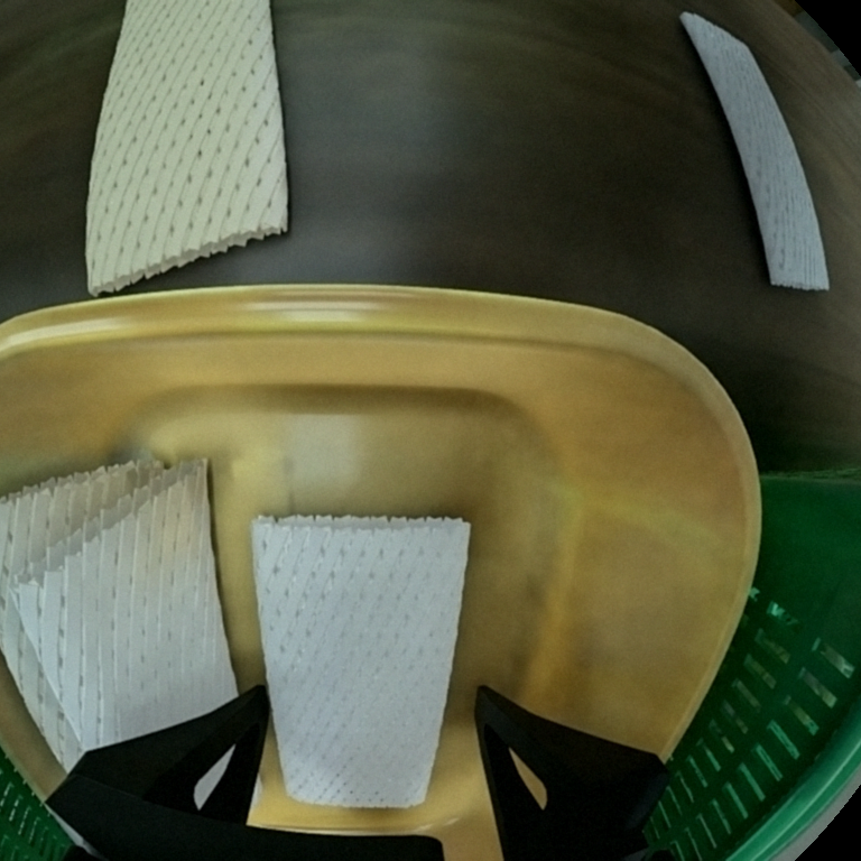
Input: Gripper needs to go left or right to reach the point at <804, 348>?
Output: right
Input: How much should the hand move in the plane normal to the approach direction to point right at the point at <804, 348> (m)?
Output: right by 0.205 / up by 0.132
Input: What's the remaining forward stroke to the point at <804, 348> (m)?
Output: 0.007
